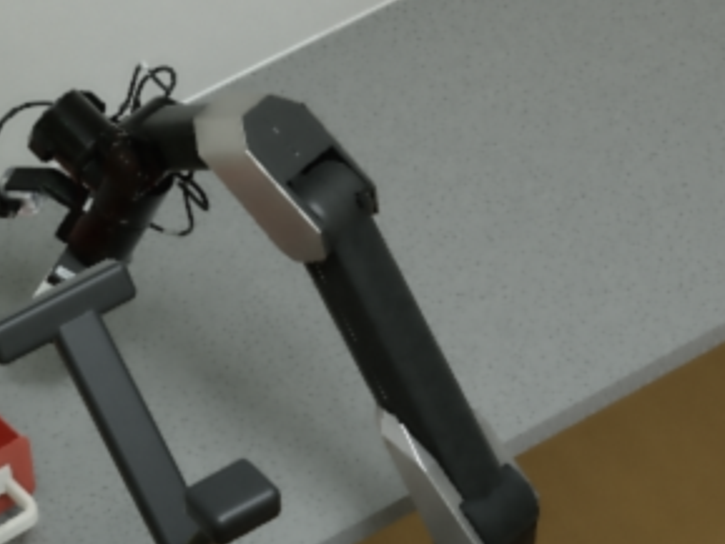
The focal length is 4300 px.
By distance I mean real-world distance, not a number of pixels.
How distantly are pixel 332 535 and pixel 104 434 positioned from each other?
52.4cm

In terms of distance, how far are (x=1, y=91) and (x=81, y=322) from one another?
0.786m

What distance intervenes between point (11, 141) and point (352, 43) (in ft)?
1.229

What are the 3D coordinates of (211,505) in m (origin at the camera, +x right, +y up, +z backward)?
(-0.109, -0.169, -3.123)

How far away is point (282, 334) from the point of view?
3.913 m

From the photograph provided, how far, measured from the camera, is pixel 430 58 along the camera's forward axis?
418.3 cm

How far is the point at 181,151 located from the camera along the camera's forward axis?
11.627 ft

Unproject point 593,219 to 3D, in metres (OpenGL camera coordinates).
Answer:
(0.215, 0.049, -4.009)

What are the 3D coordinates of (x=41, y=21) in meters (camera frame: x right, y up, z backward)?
(-0.296, 0.231, -3.970)

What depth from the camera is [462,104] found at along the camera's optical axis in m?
4.134

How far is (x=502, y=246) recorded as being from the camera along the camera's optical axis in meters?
3.986

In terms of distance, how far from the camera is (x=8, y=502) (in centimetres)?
375.7

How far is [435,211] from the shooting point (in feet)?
13.204

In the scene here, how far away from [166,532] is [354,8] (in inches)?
42.94

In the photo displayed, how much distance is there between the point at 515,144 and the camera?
408.9 cm

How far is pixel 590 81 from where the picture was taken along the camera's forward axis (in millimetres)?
4151

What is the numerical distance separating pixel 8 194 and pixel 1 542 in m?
0.300

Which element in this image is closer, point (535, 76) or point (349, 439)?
point (349, 439)

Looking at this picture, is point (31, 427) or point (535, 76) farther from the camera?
point (535, 76)

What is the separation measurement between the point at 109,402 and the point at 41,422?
0.610m
